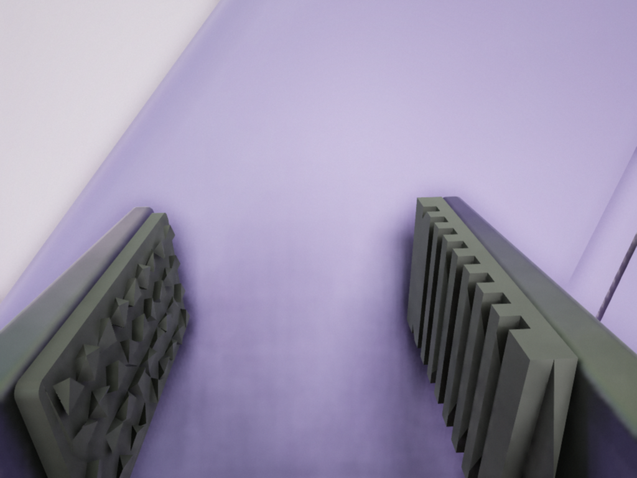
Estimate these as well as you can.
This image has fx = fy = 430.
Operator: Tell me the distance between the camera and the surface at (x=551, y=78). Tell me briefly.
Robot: That's 91 millimeters.
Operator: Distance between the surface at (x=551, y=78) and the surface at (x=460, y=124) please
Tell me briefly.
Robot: They're about 22 millimeters apart.
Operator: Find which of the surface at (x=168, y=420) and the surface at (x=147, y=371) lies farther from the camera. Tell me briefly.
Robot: The surface at (x=168, y=420), by depth.
